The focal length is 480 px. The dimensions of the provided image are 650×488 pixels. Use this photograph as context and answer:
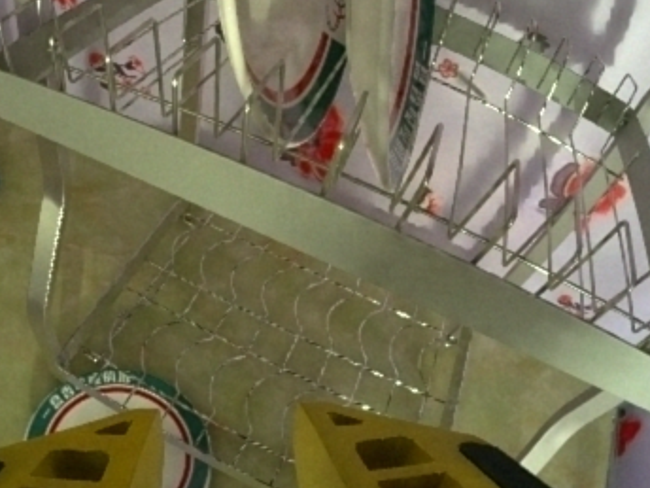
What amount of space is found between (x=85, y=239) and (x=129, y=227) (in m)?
0.057

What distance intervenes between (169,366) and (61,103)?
363 millimetres

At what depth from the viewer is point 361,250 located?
17.3 cm

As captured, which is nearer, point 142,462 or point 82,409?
point 142,462

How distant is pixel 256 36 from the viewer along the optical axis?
21.2 cm

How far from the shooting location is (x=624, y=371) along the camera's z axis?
6.72 inches

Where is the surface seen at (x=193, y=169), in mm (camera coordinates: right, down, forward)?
(-48, -28, 171)

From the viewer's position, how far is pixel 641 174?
289 millimetres

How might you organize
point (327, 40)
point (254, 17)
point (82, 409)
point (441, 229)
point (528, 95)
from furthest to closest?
point (441, 229) > point (528, 95) > point (82, 409) > point (327, 40) > point (254, 17)

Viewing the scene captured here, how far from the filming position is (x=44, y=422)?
382mm

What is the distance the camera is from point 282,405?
48.4cm

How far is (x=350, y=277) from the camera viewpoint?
2.009ft

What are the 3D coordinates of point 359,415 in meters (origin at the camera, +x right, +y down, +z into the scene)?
(0.007, 0.031, 0.084)

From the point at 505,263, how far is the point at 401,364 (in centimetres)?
36.8

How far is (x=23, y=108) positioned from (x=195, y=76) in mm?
272

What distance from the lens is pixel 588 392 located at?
0.262 m

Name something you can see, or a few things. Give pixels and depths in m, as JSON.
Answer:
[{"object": "silver dish rack", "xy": [220, 190], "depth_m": 0.175}]

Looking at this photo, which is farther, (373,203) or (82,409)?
(373,203)
